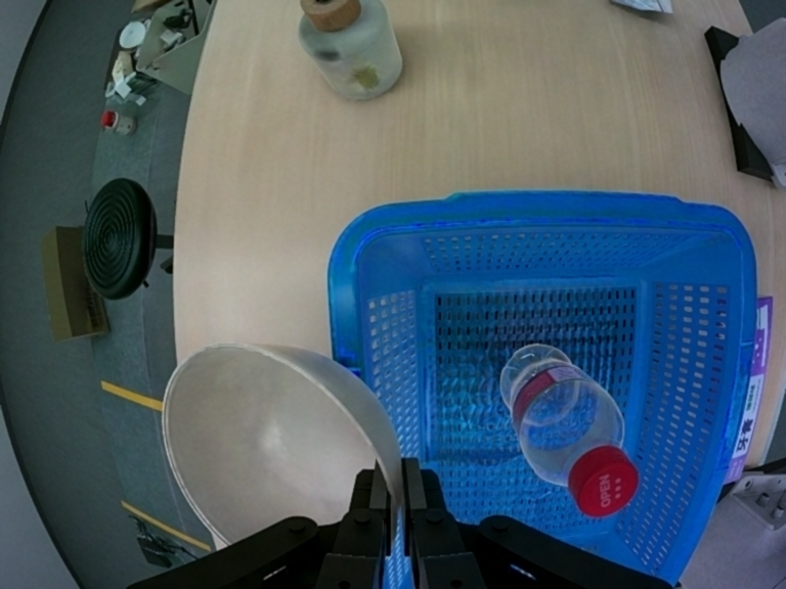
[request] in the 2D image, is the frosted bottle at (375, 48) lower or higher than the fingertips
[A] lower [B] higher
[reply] B
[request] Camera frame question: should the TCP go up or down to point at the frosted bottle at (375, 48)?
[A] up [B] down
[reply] A
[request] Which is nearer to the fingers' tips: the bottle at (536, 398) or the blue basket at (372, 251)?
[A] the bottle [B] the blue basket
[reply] A
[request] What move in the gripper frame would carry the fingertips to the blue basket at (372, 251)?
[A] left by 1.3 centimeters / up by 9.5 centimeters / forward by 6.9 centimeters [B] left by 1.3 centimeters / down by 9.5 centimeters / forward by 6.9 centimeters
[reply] A
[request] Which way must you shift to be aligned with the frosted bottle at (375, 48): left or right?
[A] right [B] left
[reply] B
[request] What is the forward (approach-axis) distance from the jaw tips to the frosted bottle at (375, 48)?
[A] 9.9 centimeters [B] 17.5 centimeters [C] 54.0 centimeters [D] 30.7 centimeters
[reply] A
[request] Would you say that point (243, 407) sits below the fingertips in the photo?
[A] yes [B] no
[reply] B
